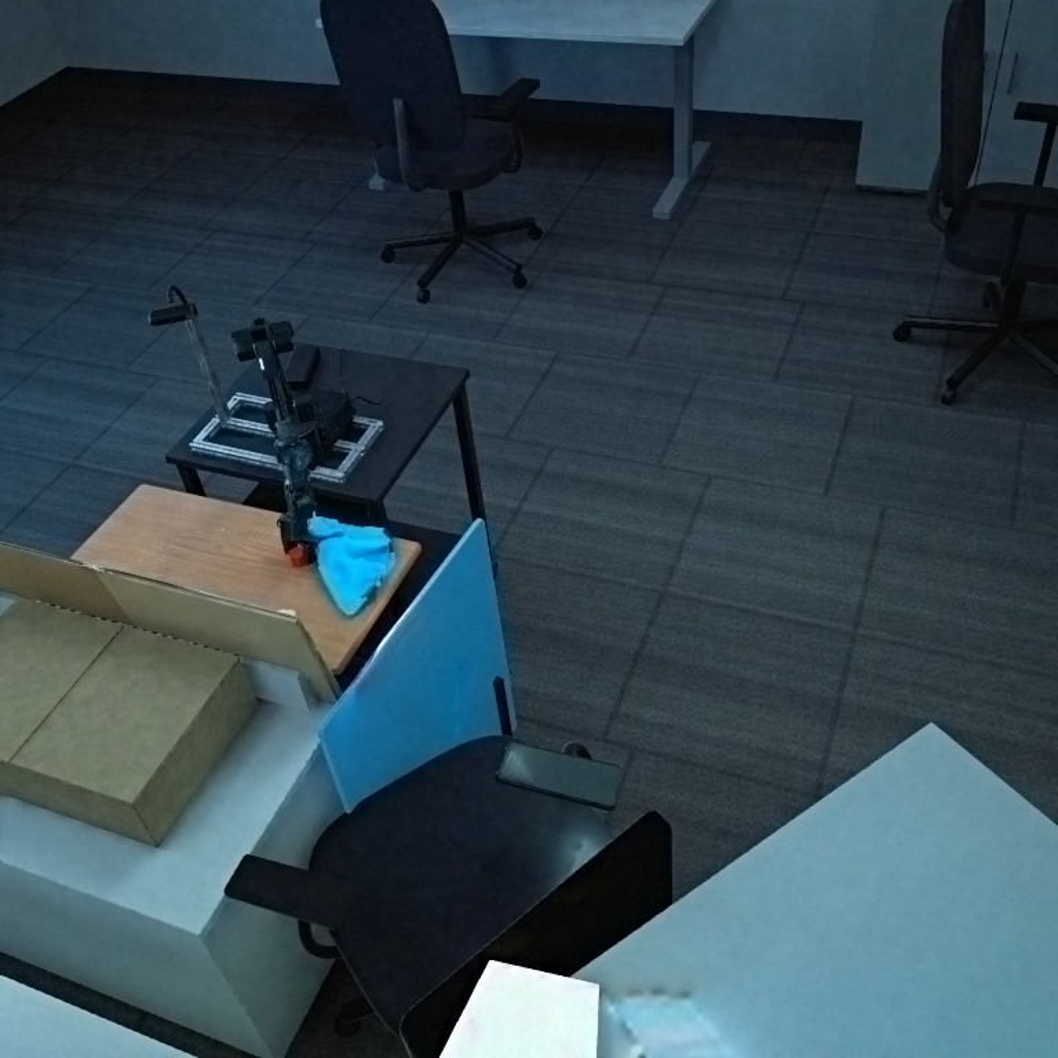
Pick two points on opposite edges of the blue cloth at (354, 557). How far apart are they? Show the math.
Physical size ≈ 14.8 cm
Opposite edges: (318, 567), (392, 547)
Size in the image = √((392 − 318)² + (567 − 547)²) = 77 px
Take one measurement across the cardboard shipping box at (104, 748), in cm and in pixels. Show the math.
Physical size ≈ 34.8 cm
Opposite edges: (85, 822), (137, 628)
Size in the image = √((137 − 85)² + (822 − 628)²) = 201 px
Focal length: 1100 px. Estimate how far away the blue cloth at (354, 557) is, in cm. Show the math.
Distance from the camera = focal length × physical size ÷ size in the image = 1100 × 14.8 ÷ 77 = 211.4 cm
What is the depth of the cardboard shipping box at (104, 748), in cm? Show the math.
Distance from the camera = focal length × physical size ÷ size in the image = 1100 × 34.8 ÷ 201 = 190.4 cm
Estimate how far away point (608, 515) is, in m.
3.171
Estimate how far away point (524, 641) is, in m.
2.851
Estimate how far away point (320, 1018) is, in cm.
217.8
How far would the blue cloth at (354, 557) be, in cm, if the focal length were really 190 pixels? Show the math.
Distance from the camera = focal length × physical size ÷ size in the image = 190 × 14.8 ÷ 77 = 36.5 cm
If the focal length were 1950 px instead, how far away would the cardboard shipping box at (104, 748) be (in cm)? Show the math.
Distance from the camera = focal length × physical size ÷ size in the image = 1950 × 34.8 ÷ 201 = 337.6 cm
